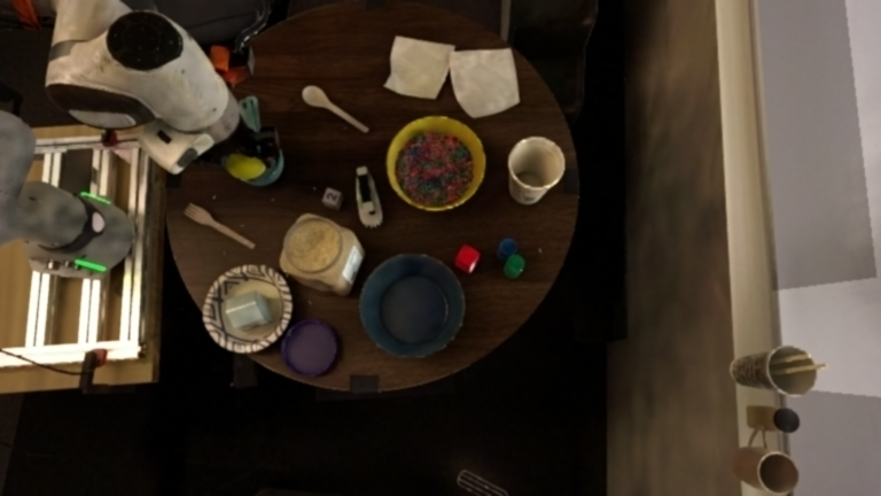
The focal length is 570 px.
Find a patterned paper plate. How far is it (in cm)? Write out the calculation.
Location: (241, 274)
Endpoints: (203, 308), (291, 308)
Size in pixels = 291 − 203 = 88 px
Actual size ≈ 15.0 cm
Distance from the camera = focal length × actual size / size in pixels = 570 × 15.0 / 88 = 97.2 cm
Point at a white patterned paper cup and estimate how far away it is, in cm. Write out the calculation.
Location: (537, 159)
Endpoints: (512, 149), (550, 187)
Size in pixels = √((550 − 512)² + (187 − 149)²) = 54 px
Actual size ≈ 9.1 cm
Distance from the camera = focal length × actual size / size in pixels = 570 × 9.1 / 54 = 96.1 cm
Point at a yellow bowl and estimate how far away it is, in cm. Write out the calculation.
Location: (461, 131)
Endpoints: (386, 163), (485, 163)
Size in pixels = 485 − 386 = 99 px
Actual size ≈ 17.4 cm
Distance from the camera = focal length × actual size / size in pixels = 570 × 17.4 / 99 = 100.2 cm
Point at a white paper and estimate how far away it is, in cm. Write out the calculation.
Location: (431, 67)
Endpoints: (391, 61), (446, 74)
Size in pixels = √((446 − 391)² + (74 − 61)²) = 57 px
Actual size ≈ 11.3 cm
Distance from the camera = focal length × actual size / size in pixels = 570 × 11.3 / 57 = 113.0 cm
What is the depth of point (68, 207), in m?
1.04
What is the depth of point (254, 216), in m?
1.04
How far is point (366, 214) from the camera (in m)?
1.01
